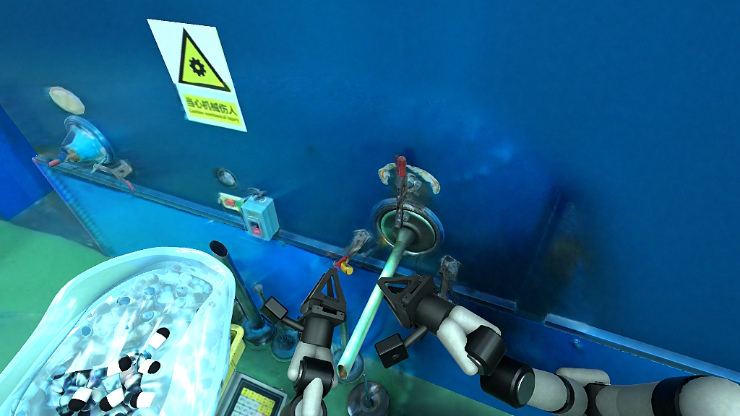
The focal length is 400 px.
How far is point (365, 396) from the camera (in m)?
1.153
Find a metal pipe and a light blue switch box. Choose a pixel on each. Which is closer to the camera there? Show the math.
Metal pipe: pixel (416, 226), depth ≈ 76.4 cm
Light blue switch box: pixel (265, 221), depth ≈ 91.5 cm
Depths: 76.4 < 91.5
Answer: metal pipe
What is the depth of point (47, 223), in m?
1.729
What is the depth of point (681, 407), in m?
0.508
